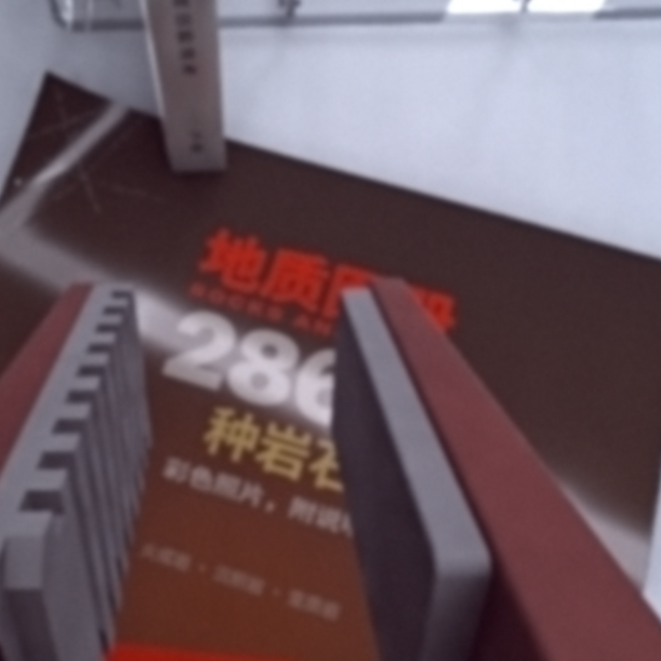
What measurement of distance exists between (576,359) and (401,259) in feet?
0.190

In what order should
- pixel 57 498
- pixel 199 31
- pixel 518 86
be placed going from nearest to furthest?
1. pixel 57 498
2. pixel 199 31
3. pixel 518 86

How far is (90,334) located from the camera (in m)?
0.057

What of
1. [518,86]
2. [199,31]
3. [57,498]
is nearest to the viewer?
[57,498]

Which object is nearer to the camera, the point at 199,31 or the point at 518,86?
the point at 199,31

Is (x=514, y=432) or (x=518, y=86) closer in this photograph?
(x=514, y=432)

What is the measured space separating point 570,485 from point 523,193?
95mm

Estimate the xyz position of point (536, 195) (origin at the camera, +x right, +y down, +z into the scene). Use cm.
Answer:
(6.4, -4.1, 23.0)

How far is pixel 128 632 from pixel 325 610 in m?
0.052

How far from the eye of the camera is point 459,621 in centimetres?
3.7

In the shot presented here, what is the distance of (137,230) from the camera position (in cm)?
20.2

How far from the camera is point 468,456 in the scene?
1.72 inches

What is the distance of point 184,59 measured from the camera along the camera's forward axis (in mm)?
171

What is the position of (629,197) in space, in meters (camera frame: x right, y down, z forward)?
(0.093, -0.040, 0.233)

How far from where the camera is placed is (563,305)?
0.687 ft

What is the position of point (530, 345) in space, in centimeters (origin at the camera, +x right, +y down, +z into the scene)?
(5.7, 0.6, 20.3)

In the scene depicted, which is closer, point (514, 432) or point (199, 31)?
point (514, 432)

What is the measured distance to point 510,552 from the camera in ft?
0.117

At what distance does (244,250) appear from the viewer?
0.669 ft

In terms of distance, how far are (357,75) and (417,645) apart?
0.226 m

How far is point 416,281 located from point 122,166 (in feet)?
0.317

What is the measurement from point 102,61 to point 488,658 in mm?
241

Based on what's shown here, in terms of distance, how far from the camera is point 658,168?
0.783ft
